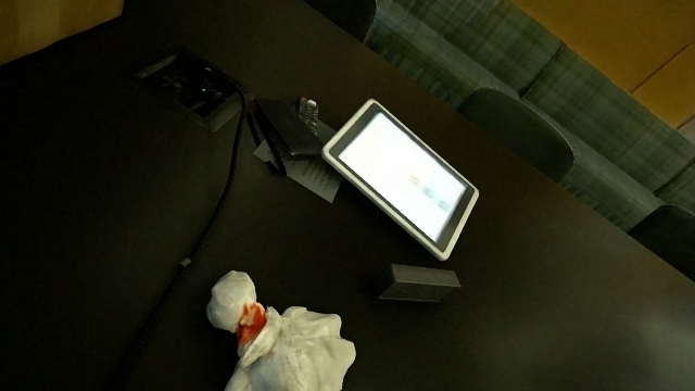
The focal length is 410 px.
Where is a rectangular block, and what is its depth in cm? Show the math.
Pixel: (428, 287)
Opposite edges: (371, 280), (460, 285)
Span in the image = sqrt((460 - 371)^2 + (285 - 280)^2) = 89 px
Physical span: about 13.4 cm
Distance = focal length * physical span / span in the image = 410 * 13.4 / 89 = 61.7 cm
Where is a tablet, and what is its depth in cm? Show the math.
Pixel: (386, 151)
Opposite edges: (343, 124), (462, 229)
Span in the image = sqrt((462 - 343)^2 + (229 - 124)^2) = 159 px
Physical span: about 27.3 cm
Distance = focal length * physical span / span in the image = 410 * 27.3 / 159 = 70.4 cm
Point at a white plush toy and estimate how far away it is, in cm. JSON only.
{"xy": [277, 365], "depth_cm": 37.2}
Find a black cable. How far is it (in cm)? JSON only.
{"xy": [137, 343], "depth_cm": 37.2}
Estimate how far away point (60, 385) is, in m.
0.332
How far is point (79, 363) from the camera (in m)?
0.348
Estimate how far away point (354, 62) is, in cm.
105.1
